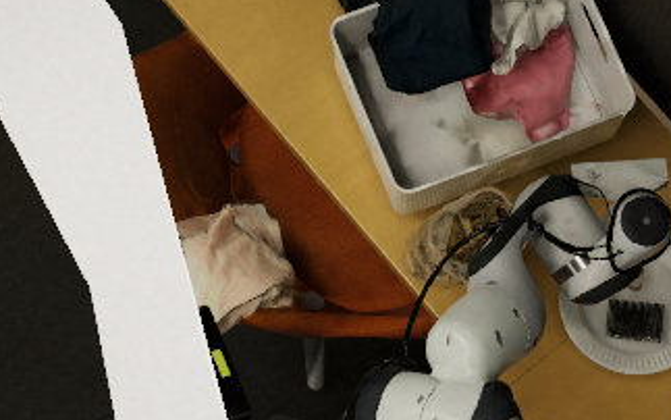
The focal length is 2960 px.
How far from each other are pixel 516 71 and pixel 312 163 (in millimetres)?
334

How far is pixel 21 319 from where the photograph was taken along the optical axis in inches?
201.49

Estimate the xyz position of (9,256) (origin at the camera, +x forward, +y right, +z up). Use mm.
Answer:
(5148, -568, -81)

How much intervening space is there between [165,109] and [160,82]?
0.158 ft

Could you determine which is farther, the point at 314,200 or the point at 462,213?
the point at 314,200

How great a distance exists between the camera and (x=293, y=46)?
4.478 m

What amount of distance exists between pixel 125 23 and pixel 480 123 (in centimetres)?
103.8

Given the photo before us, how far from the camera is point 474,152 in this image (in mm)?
4432

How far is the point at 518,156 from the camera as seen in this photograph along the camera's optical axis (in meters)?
4.312

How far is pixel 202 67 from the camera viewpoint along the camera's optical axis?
4.644 m

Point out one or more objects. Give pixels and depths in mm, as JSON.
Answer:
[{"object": "dark blue cloth", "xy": [424, 42], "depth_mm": 4364}, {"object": "white plastic basket", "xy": [474, 152], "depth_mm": 4432}]

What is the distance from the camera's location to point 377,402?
145.56 inches

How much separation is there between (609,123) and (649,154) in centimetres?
13.3

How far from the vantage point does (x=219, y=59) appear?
4.470m

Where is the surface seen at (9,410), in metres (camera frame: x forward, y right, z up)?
(5.073, -0.559, -0.344)

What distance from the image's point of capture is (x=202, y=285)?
14.143 ft
